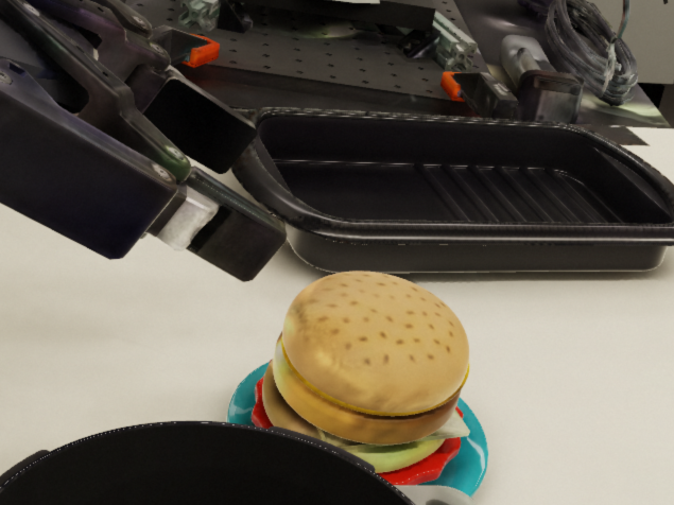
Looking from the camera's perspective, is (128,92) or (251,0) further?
(251,0)

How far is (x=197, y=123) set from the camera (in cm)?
41.8

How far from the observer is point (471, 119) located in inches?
27.84

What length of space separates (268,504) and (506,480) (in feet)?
0.508

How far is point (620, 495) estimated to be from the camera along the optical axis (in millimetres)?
460

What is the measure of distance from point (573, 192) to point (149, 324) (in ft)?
0.984

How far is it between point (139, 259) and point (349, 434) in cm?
19.2

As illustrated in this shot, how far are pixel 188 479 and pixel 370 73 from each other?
65.5 cm

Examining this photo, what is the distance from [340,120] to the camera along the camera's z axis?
2.224 ft

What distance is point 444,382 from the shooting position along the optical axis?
406mm

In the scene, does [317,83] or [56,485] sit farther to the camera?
[317,83]

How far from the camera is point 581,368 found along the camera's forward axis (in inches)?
21.20

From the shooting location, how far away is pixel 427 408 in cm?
40.8

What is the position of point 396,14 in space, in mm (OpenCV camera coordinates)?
(49, -196, 982)

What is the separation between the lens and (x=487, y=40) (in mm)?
1123

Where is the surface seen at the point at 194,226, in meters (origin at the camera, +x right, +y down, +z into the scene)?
(-0.040, -0.007, 0.341)

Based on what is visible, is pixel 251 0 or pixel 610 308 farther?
pixel 251 0

